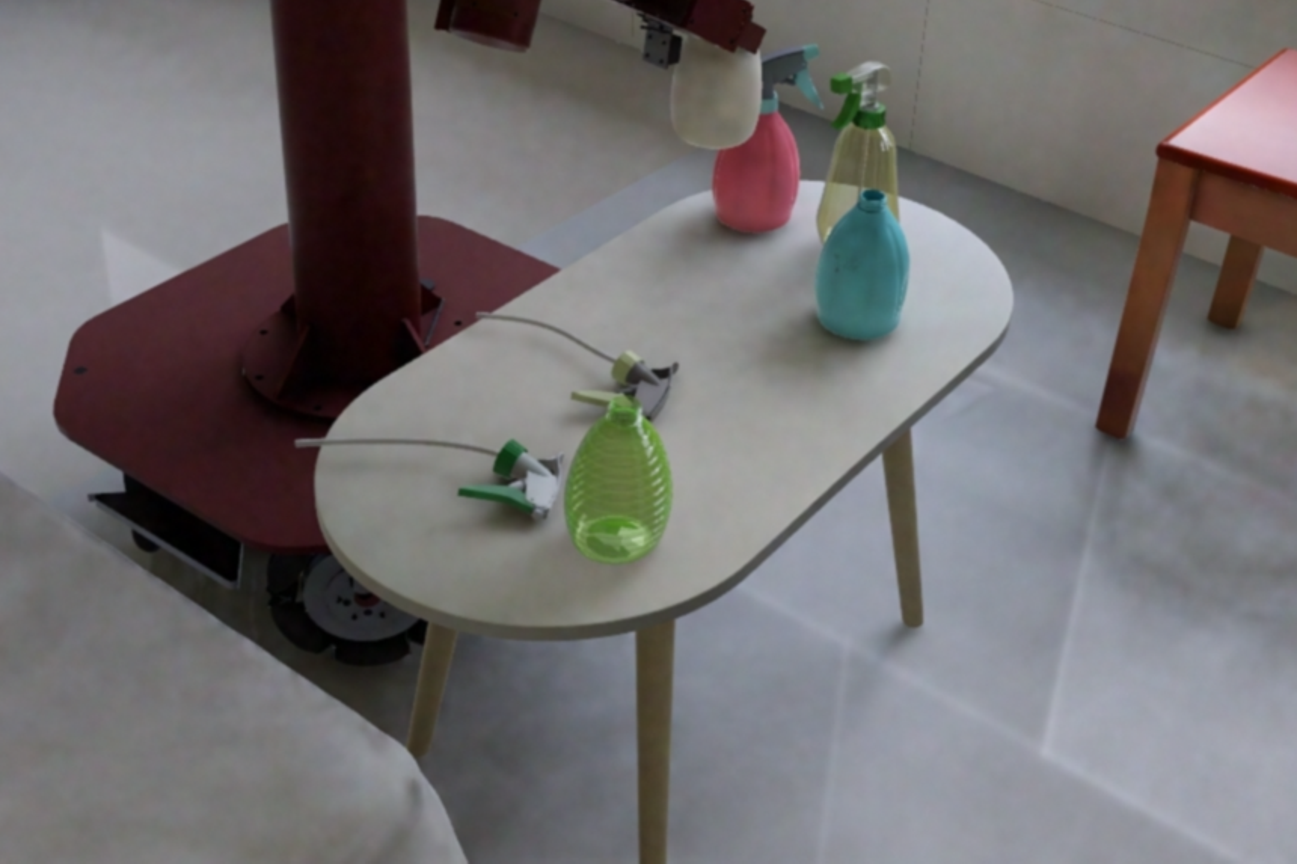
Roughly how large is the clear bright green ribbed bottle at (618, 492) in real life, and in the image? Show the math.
Physical span ~ 13.4 cm
Endpoints: (618, 396), (618, 565)
Apparent span = 565 - 396 = 169 px
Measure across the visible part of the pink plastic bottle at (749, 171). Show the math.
Physical span ~ 8.8 cm
Endpoints: (713, 171), (798, 171)
Apparent span = 798 - 713 = 85 px
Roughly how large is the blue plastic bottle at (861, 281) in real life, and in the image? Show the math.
Physical span ~ 14.3 cm
Endpoints: (853, 338), (874, 190)
Apparent span = sqrt((874 - 853)**2 + (338 - 190)**2) = 149 px
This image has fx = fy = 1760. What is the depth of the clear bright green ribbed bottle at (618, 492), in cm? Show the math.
Distance = focal length * physical span / apparent span = 1760 * 13.4 / 169 = 139.6 cm
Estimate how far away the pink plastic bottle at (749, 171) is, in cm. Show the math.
Distance = focal length * physical span / apparent span = 1760 * 8.8 / 85 = 182.2 cm
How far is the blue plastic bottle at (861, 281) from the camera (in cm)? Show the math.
Distance = focal length * physical span / apparent span = 1760 * 14.3 / 149 = 168.9 cm
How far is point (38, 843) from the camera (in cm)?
109.6
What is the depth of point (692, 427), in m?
1.542
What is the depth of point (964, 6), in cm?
274.6
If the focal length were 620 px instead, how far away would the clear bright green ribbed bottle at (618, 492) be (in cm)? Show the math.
Distance = focal length * physical span / apparent span = 620 * 13.4 / 169 = 49.2 cm
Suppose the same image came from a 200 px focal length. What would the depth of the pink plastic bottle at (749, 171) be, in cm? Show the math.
Distance = focal length * physical span / apparent span = 200 * 8.8 / 85 = 20.7 cm
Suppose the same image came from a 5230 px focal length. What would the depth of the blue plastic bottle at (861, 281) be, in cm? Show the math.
Distance = focal length * physical span / apparent span = 5230 * 14.3 / 149 = 501.9 cm
